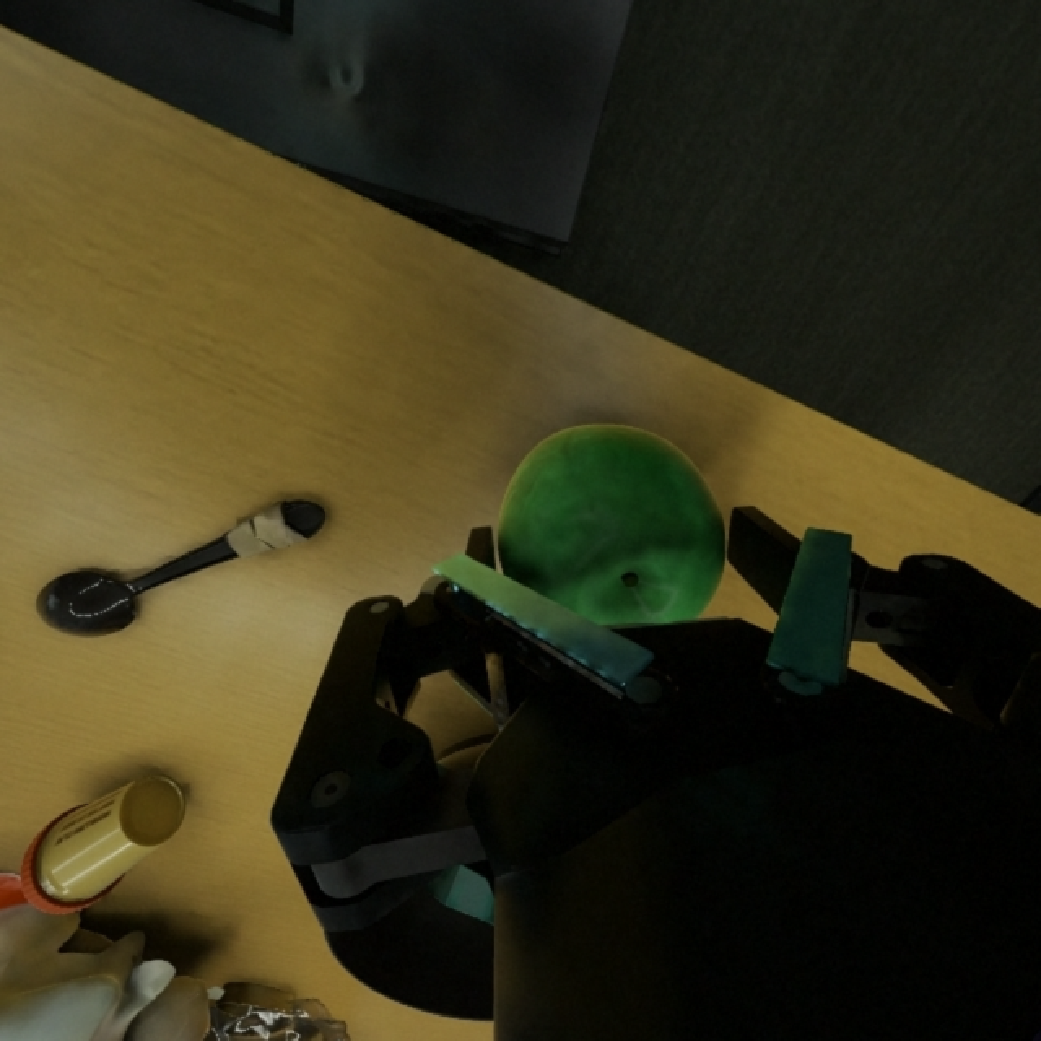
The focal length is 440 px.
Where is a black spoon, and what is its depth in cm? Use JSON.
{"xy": [106, 614], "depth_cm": 20.3}
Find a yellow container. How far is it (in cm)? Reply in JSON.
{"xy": [88, 830], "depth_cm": 22.9}
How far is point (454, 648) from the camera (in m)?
0.11
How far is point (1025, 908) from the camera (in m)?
0.03
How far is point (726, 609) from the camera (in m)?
0.22
